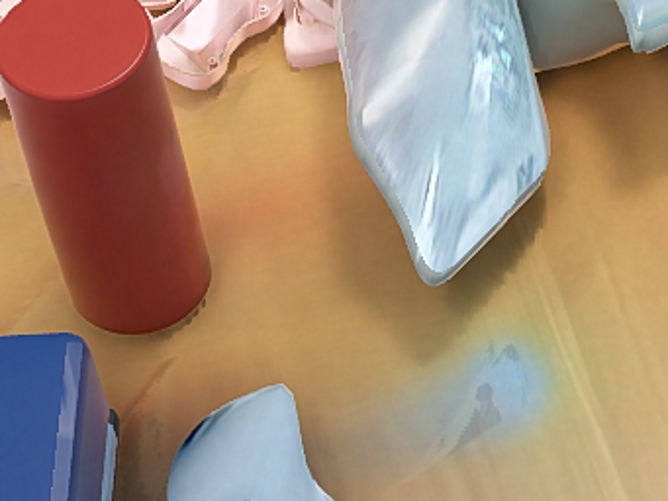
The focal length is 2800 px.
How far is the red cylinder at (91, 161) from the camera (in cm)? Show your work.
Physical size ≈ 7.7 cm
Opposite edges: (29, 177), (179, 139)
Size in pixels = √((179 − 29)² + (177 − 139)²) = 155 px
Depth = focal length × physical size / size in pixels = 2800 × 7.7 / 155 = 139.1 cm
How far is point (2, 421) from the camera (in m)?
1.341
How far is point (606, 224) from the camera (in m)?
1.531
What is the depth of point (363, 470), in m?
1.441
